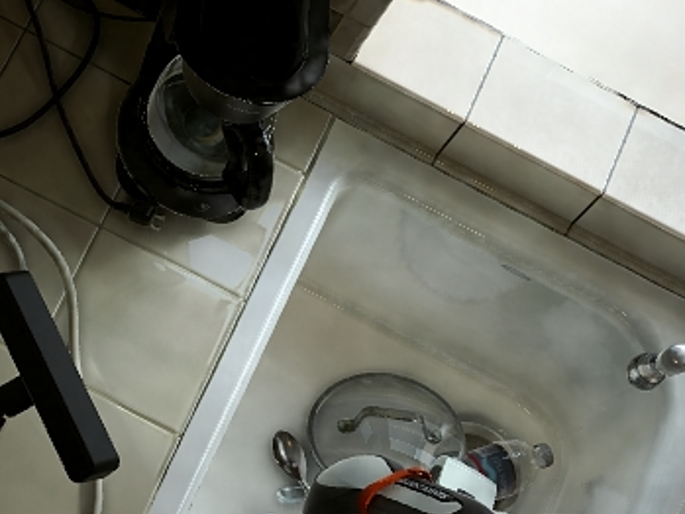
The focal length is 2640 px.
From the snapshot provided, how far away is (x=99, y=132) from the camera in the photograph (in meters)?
2.565

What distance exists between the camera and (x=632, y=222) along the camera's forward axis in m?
2.630

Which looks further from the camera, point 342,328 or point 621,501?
point 342,328

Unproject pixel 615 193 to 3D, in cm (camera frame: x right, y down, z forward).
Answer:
(26.8, -6.3, 260.7)

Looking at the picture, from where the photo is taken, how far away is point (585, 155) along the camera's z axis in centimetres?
261.3

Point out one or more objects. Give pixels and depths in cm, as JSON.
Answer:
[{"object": "white cable", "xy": [14, 216], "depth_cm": 243.1}, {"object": "metal spoon", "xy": [289, 450], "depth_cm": 276.8}]

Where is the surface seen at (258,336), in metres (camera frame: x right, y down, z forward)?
(-0.081, 0.076, 2.536)

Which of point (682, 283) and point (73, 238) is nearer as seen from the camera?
point (73, 238)

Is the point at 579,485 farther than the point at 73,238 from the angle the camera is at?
Yes

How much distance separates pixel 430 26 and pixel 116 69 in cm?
31.3

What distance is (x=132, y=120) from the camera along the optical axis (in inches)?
99.43

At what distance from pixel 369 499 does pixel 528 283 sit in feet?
1.532

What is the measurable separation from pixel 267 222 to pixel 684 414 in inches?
18.03

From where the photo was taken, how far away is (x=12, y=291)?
201.9 centimetres

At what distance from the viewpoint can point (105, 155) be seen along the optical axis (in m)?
2.558

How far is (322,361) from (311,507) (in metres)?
0.495

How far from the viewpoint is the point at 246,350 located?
8.290 feet

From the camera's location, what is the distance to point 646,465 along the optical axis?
262.5cm
